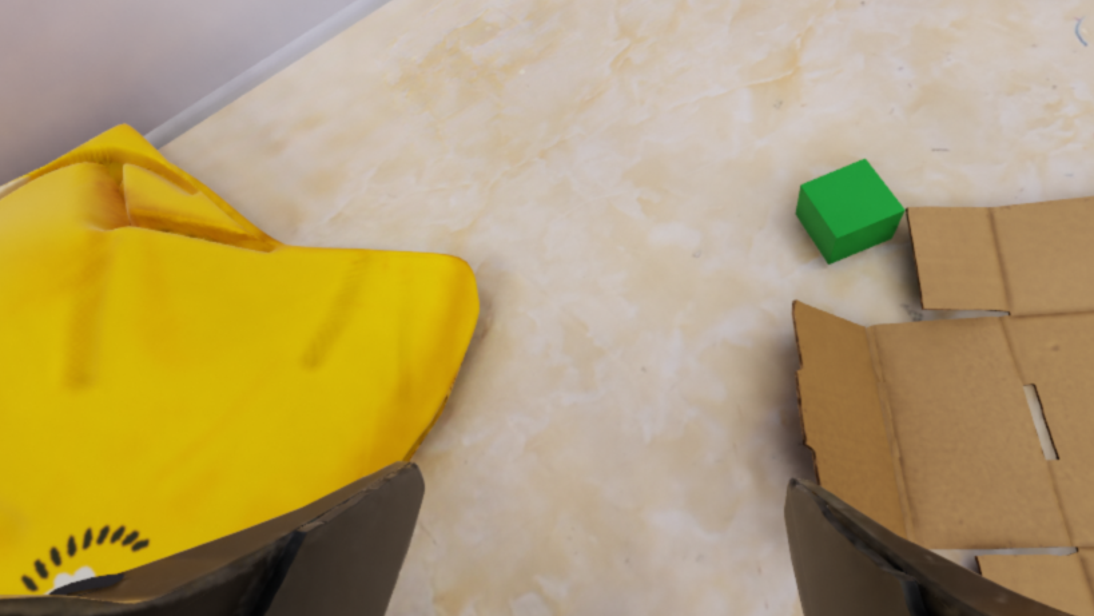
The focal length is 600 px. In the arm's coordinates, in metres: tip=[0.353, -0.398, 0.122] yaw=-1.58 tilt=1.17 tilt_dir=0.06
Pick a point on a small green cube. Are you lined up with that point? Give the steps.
Small green cube: at (835, 222)
Going straight down, the gripper lands at: (651, 523)
Error right in the image ≈ 0.081 m
Error up in the image ≈ 0.122 m
Image right, in the arm's axes = (cos(yaw), sin(yaw)) = (cos(-1.58), sin(-1.58)) = (-0.009, -1.000)
Image up, in the arm's axes = (-sin(yaw), cos(yaw)) = (1.000, -0.009)
Move = error right × image right + error up × image up = 0.081 × (-0.009, -1.000) + 0.122 × (1.000, -0.009) = (0.121, -0.082) m
New position = tip + move = (0.353, -0.398) + (0.121, -0.082) = (0.474, -0.480) m
Length of the move = √(0.121² + (-0.082)²) = 0.146 m
Lined up (within 0.02 m)? 0.146 ≥ 0.02, so no
